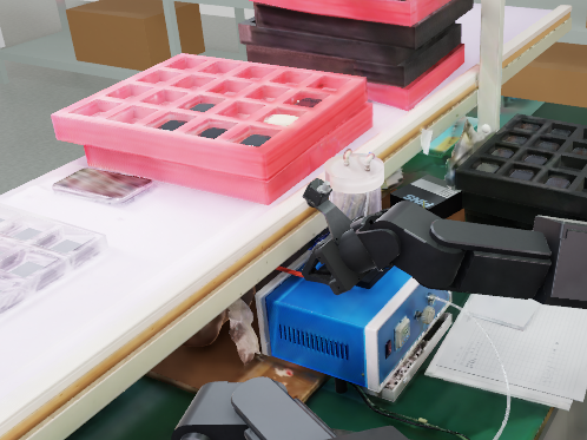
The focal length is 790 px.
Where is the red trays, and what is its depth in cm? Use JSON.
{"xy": [175, 89], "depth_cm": 127.0}
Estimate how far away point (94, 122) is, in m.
1.147
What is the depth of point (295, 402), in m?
0.674
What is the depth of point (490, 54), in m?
1.468
